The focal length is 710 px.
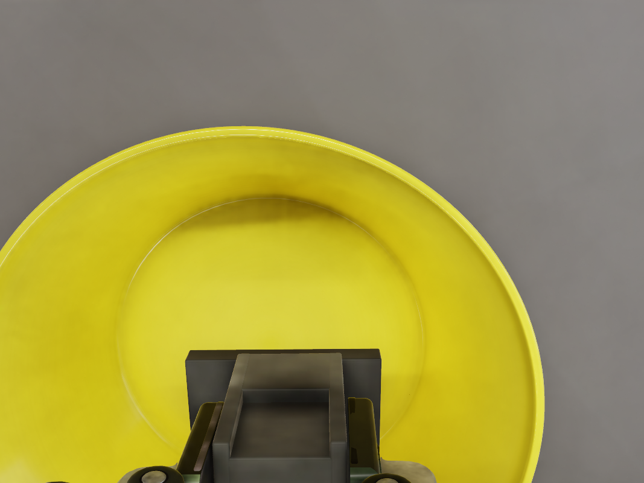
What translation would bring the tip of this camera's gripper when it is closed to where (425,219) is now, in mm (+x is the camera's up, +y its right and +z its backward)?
(58, 41, -22)

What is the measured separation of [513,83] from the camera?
0.255 metres

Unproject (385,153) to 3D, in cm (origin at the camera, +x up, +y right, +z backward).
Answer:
(3.3, 2.4, -26.2)

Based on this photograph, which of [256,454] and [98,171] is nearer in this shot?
[256,454]

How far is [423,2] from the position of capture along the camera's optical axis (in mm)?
248

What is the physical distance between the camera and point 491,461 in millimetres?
234

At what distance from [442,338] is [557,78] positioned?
0.337ft

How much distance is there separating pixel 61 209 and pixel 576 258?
0.185 metres

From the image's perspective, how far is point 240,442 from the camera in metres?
0.171

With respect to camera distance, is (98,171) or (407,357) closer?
(98,171)

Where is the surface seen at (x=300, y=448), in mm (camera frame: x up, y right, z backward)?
(-49, -5, -169)

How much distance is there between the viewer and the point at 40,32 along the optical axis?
25.2cm

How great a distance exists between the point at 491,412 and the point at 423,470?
84mm

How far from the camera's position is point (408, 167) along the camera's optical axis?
0.263m

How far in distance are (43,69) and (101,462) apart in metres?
0.144

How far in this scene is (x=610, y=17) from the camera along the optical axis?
249 millimetres

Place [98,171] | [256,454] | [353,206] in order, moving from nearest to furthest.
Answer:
1. [256,454]
2. [98,171]
3. [353,206]

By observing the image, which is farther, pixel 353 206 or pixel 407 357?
pixel 407 357

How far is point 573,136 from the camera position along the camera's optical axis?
259mm

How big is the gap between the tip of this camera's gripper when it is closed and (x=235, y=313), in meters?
0.089

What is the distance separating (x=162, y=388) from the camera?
11.10 inches

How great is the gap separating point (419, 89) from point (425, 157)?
0.081 feet

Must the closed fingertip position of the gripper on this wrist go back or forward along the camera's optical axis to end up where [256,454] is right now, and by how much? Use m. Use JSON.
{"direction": "back", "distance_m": 0.026}

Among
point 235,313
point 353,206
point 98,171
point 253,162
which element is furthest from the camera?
point 235,313

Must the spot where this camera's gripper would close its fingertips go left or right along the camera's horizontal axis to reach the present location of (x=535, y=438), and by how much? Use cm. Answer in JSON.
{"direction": "right", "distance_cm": 7.5}

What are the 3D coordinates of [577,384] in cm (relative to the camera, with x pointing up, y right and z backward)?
(-5.7, 10.3, -28.4)
